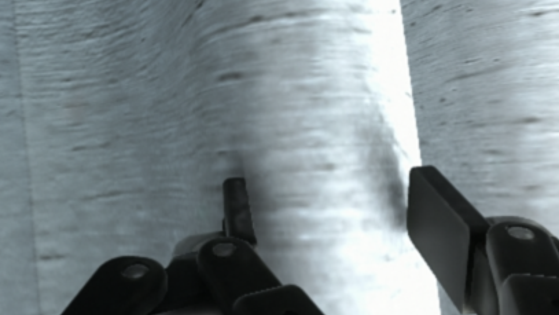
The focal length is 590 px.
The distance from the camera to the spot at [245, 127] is 16 centimeters.
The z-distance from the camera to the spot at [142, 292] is 11 centimeters.
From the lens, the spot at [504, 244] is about 12 centimeters away.
